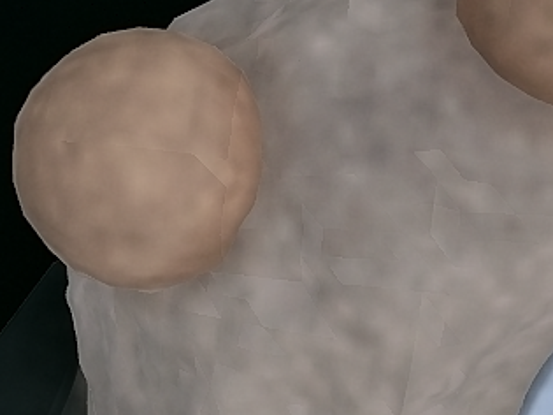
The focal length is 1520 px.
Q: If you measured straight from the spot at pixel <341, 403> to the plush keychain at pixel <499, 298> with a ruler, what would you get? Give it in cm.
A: 1.2 cm.
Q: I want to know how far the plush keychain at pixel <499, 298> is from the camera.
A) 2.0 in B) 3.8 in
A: B
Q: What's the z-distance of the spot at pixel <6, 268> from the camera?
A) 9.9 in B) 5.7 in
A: B
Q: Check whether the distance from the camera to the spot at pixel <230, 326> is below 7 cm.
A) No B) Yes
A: A
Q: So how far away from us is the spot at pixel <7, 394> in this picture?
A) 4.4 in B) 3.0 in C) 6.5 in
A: A
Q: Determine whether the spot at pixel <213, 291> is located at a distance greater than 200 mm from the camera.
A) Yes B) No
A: B
